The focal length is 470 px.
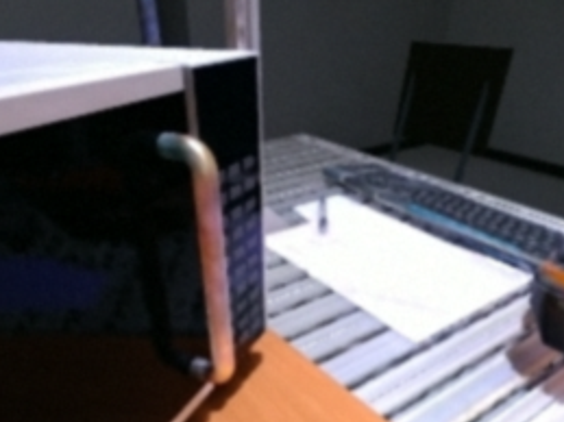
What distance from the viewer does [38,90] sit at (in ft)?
0.641

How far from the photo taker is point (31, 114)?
0.193 meters

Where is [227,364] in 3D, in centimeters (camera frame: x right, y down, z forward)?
(-3.6, 10.5, 30.3)

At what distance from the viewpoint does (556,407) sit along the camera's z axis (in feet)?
1.245

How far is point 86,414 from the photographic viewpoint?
23.8 cm

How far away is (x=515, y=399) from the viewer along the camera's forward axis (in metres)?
0.405

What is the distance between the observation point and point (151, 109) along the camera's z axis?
25.3cm

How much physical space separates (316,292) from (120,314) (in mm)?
325

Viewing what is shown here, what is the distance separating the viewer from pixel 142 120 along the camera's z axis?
249 millimetres

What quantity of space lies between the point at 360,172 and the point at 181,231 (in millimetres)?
623

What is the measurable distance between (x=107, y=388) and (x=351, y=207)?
22.75 inches

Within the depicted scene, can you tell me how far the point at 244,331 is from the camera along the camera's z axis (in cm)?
38.4

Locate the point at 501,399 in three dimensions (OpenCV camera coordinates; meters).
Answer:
(0.189, 0.166, 0.392)

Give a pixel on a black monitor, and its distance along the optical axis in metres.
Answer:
[151, 7], 0.579 metres

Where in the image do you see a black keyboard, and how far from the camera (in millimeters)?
(401, 188), 802 millimeters

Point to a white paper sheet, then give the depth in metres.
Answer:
[421,270], 0.588 metres
